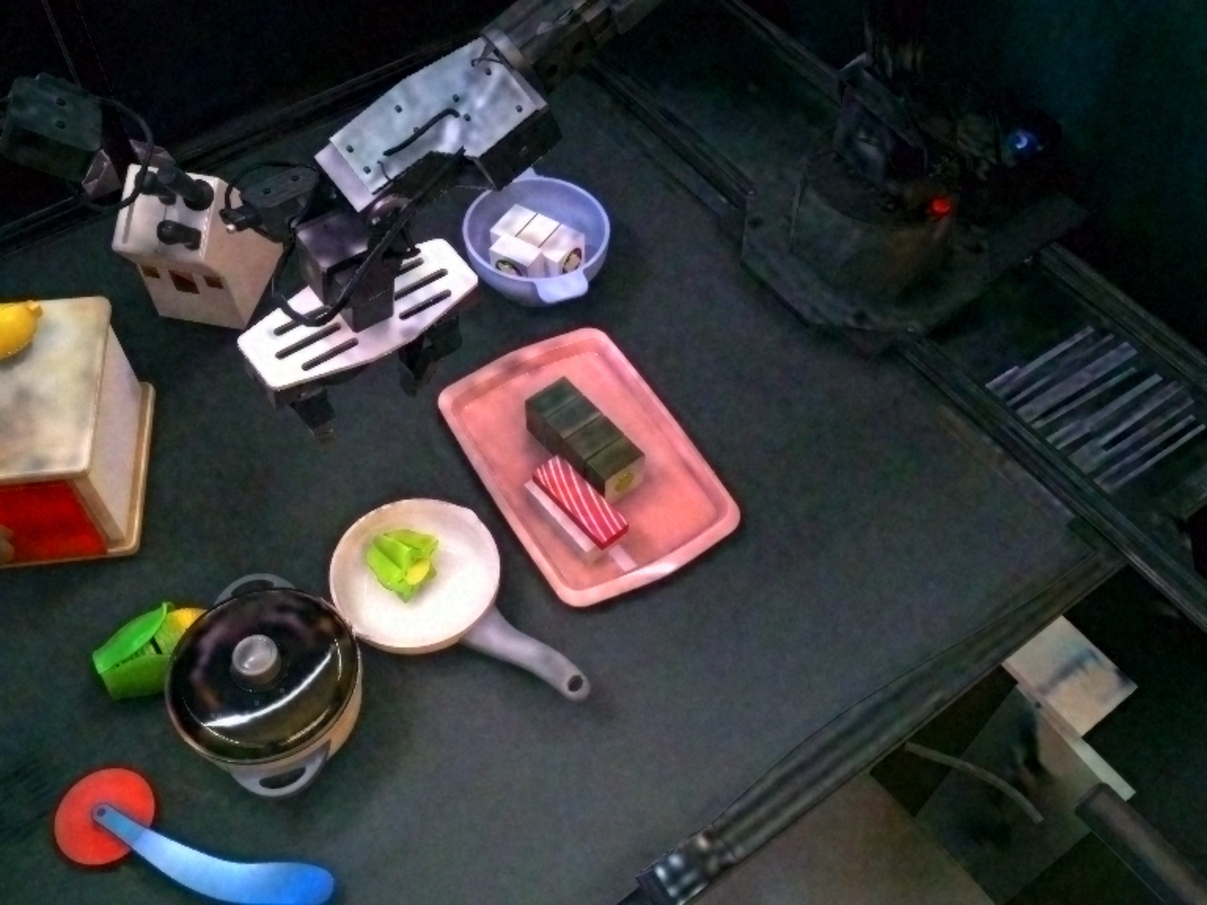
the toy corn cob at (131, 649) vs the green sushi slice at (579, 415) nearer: The toy corn cob
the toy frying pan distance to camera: 812 mm
